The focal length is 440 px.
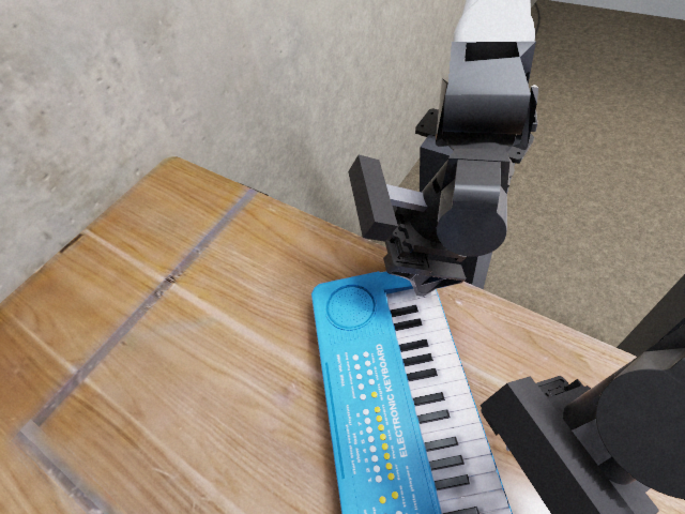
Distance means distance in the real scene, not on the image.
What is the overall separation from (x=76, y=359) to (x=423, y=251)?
0.516 meters

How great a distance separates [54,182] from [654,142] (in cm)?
217.3

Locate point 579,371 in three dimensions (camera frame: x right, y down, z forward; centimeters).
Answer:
(28.4, 13.7, 52.5)

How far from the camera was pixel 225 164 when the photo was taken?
3.292 ft

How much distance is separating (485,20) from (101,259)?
0.668m

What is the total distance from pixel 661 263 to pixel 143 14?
5.650ft

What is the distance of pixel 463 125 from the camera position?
1.237 feet

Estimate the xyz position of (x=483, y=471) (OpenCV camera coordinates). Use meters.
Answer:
(0.144, 0.220, 0.449)

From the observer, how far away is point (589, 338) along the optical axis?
54.6cm

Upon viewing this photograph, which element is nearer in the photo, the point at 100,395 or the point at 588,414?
the point at 588,414

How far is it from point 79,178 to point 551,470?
2.584 feet

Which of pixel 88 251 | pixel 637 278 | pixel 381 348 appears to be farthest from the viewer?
pixel 637 278

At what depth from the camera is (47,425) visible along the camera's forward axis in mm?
575

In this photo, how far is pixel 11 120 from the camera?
0.624 meters

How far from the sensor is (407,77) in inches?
62.82

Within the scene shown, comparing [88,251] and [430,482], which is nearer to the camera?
[430,482]

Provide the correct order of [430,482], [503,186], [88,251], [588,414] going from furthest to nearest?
[88,251]
[430,482]
[503,186]
[588,414]

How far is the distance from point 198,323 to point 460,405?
376 millimetres

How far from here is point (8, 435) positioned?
574 millimetres

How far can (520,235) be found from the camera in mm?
1692

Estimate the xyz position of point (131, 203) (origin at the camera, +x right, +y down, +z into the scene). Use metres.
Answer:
(-0.385, -0.097, 0.799)

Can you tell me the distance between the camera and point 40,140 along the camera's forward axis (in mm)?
665

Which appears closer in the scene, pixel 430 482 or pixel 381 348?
pixel 430 482
